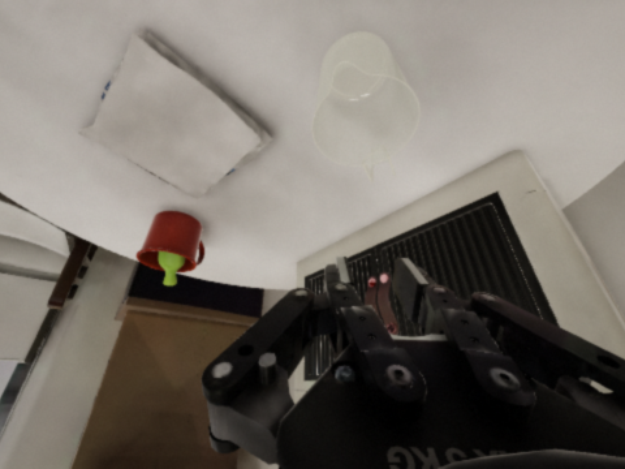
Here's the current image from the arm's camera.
Operator: From the camera's point of view, is the clear jug @ (363, 116) more than 630 millimeters away? Answer yes or no.
Robot: No.
Operator: From where this photo was taken, how far away is the folded towel @ (203, 119) (mm)? Digits only.
Robot: 272
Operator: From this vantage point, how far off is the red mug @ (184, 235) (mm)? Digits only.
Robot: 429
Operator: i need the depth for the point at (509, 330)
Report lengths in mm. Digits only.
Robot: 101
Operator: Give me the range from the camera to the point at (498, 67). Report lengths in mm. Digits only.
Robot: 249
Operator: In three-dimensional space, how far apart are the folded towel @ (203, 119) and the point at (509, 330) (mm)? Digits only.
Robot: 299
Operator: In this picture, how far from the camera is the point at (91, 288) (mm)? Digits only.
Robot: 1190
Operator: What depth would a depth sensor at the camera report for the point at (189, 267) (mm)? Digits only.
Robot: 466
